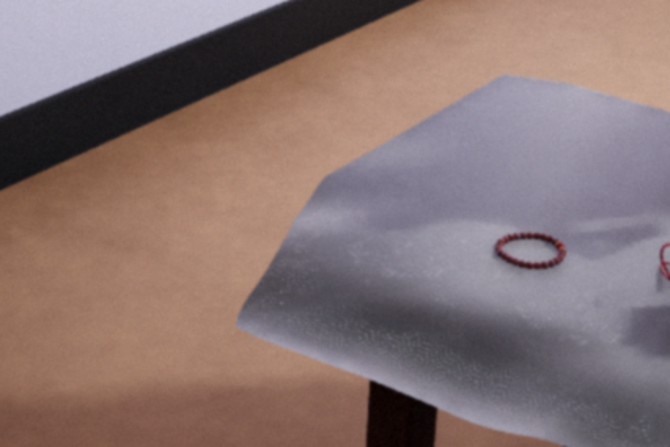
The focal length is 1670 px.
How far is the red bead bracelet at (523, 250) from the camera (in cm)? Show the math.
Real size ~ 6.0 cm
Edges: (495, 250), (564, 250)
Apparent size = 564 - 495 = 69 px
Depth = focal length * real size / apparent size = 1670 * 6.0 / 69 = 145.2 cm
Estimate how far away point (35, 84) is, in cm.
242.6
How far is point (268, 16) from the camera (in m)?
2.866
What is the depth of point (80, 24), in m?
2.476
